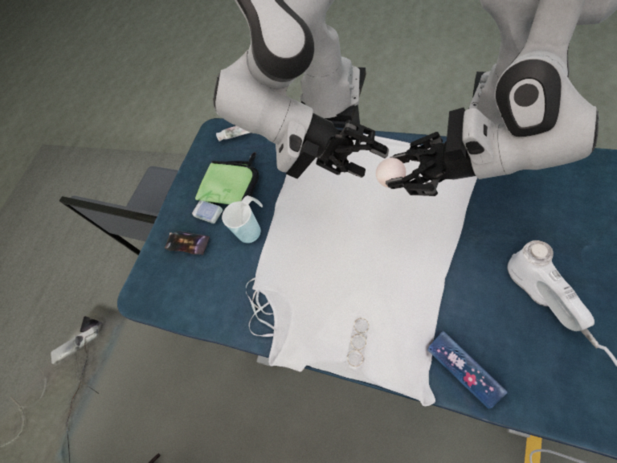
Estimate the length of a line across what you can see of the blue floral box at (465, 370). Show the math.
Physical span ≈ 5.2 cm
Endpoints: (457, 379), (475, 361)
Span in pixels = √((475 − 457)² + (379 − 361)²) = 25 px
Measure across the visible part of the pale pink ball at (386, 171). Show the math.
Physical span ≈ 5.9 cm
Endpoints: (376, 178), (402, 163)
Span in pixels = √((402 − 376)² + (178 − 163)²) = 30 px
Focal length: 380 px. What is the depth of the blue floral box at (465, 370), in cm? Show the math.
Depth = focal length × physical span ÷ span in pixels = 380 × 5.2 ÷ 25 = 79.0 cm
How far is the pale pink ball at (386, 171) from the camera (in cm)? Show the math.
Depth = focal length × physical span ÷ span in pixels = 380 × 5.9 ÷ 30 = 74.7 cm
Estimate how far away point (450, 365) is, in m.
0.780
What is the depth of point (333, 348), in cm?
86.5
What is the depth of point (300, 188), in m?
1.081
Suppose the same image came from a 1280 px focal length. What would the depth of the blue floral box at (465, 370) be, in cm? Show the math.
Depth = focal length × physical span ÷ span in pixels = 1280 × 5.2 ÷ 25 = 266.2 cm
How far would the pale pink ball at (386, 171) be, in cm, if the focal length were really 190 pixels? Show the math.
Depth = focal length × physical span ÷ span in pixels = 190 × 5.9 ÷ 30 = 37.4 cm
